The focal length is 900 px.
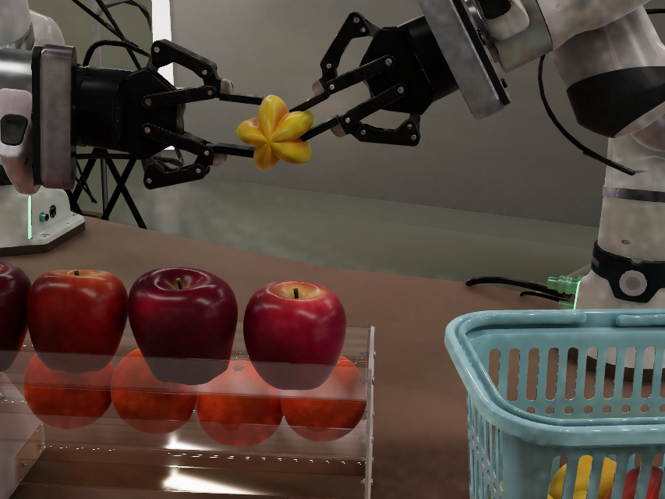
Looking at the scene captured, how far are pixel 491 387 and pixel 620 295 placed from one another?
492 millimetres

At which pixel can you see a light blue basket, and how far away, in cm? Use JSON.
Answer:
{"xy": [609, 436], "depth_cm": 64.1}

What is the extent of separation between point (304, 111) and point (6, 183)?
2.848 feet

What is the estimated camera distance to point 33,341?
0.676 m

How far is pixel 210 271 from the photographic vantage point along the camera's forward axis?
1506 mm

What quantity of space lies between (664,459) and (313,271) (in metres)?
0.745

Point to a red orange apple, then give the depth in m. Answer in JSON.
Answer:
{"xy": [82, 327], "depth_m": 0.658}

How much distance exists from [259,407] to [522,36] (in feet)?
1.266

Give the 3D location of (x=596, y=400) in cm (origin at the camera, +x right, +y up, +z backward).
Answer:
(25.8, -14.7, -87.2)

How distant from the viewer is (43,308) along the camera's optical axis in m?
0.658

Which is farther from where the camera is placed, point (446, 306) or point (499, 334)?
point (446, 306)

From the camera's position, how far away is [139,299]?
2.158 ft

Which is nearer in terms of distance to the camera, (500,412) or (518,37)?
(500,412)

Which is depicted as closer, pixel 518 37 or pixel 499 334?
pixel 518 37

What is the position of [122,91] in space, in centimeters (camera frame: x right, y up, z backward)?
(-19.1, 14.4, -82.6)

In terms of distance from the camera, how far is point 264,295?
664mm

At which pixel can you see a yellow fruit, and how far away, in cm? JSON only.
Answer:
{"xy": [285, 144], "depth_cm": 80.2}

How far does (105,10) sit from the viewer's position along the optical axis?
0.997 metres

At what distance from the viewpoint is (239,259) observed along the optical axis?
61.92 inches

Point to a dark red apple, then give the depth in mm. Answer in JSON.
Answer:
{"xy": [200, 306], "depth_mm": 644}

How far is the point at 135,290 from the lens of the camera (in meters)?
0.667
